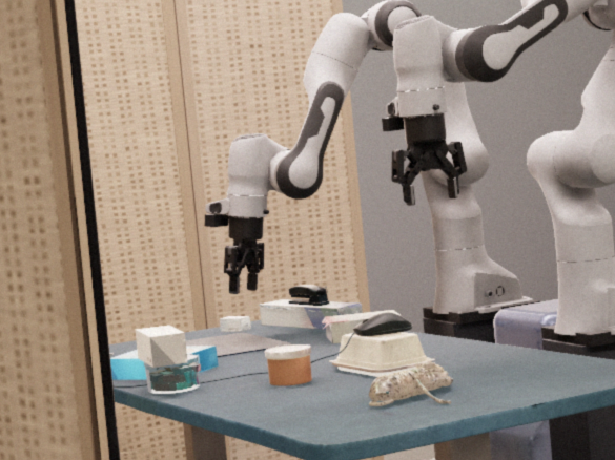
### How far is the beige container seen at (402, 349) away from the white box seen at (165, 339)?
0.43 meters.

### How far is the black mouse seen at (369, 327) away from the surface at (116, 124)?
1.29 meters.

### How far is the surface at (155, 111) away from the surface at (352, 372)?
1.32 meters.

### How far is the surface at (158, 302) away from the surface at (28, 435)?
1.99 meters.

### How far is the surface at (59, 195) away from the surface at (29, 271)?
0.14 meters.

